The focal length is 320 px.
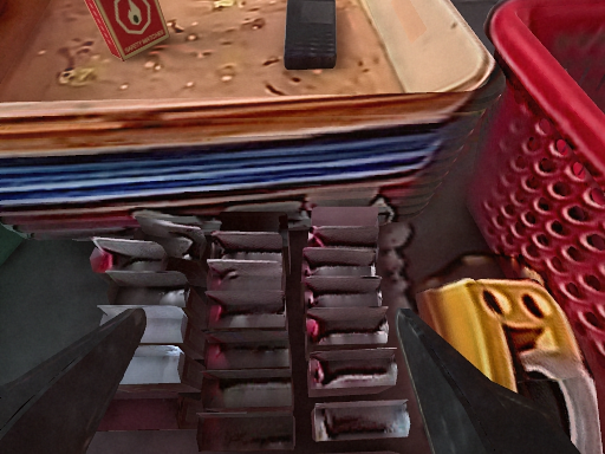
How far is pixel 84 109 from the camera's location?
0.567 feet

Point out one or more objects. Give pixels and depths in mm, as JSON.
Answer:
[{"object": "black keypad phone", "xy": [318, 26], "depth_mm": 316}]

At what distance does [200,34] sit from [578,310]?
1.403 ft

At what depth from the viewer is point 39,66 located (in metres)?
0.299

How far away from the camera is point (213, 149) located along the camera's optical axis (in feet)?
0.683

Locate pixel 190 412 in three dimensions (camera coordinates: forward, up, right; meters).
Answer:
(0.232, -0.136, -0.082)

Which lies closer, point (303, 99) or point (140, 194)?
point (303, 99)

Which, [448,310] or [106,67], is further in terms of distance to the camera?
[106,67]

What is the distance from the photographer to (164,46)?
0.320m

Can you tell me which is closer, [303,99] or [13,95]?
[303,99]

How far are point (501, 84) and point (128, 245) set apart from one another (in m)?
0.294

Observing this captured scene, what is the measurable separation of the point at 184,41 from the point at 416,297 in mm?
352

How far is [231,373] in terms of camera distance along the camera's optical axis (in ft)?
0.709

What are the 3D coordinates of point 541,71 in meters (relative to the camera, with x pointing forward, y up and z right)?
(0.216, 0.106, 0.164)

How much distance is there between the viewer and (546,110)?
0.701ft

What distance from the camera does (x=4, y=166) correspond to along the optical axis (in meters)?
0.218

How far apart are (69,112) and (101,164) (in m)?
0.051

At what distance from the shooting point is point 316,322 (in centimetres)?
25.0
